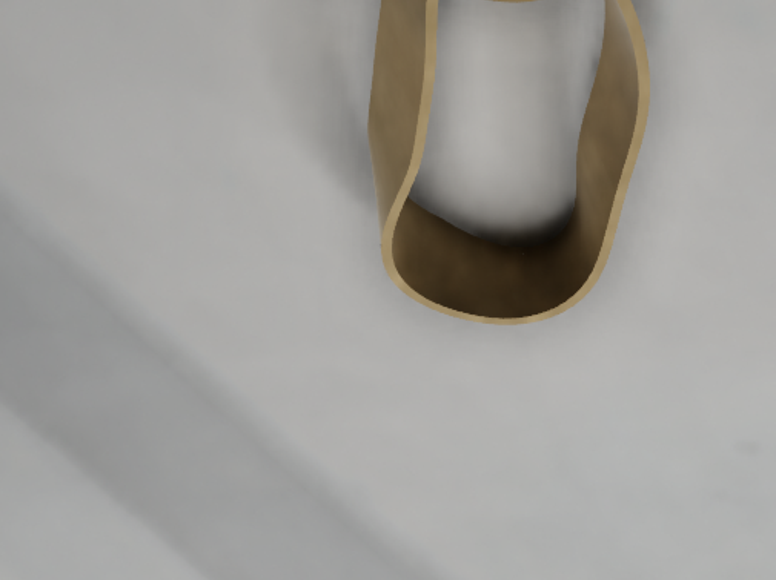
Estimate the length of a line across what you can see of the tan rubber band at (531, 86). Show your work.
Real size ≈ 2.8 cm
Opposite edges: (373, 70), (649, 98)
Size in the image = √((649 - 373)² + (98 - 70)²) = 277 px
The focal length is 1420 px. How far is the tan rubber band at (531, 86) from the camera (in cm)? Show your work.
Depth = focal length × real size / size in the image = 1420 × 2.8 / 277 = 14.4 cm
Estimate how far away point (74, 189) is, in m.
0.157
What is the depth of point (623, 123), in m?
0.139
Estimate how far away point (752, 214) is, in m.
0.158
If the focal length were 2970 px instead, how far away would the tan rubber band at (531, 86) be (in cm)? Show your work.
Depth = focal length × real size / size in the image = 2970 × 2.8 / 277 = 30.0 cm
